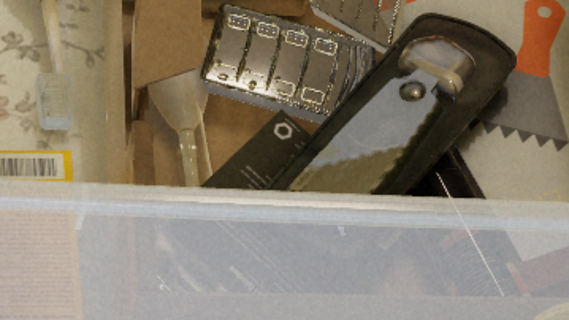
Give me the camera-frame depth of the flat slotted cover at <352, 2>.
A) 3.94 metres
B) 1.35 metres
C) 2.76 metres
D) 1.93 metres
D) 1.93 metres

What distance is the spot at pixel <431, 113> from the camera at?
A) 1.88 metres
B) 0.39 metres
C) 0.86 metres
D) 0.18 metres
A) 1.88 metres

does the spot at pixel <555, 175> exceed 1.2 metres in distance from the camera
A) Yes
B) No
A) Yes

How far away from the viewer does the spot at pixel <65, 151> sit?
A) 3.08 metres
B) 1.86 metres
B) 1.86 metres

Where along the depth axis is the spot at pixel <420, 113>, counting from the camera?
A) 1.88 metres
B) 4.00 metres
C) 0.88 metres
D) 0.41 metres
A) 1.88 metres

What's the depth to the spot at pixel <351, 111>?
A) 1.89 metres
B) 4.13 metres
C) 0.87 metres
A) 1.89 metres

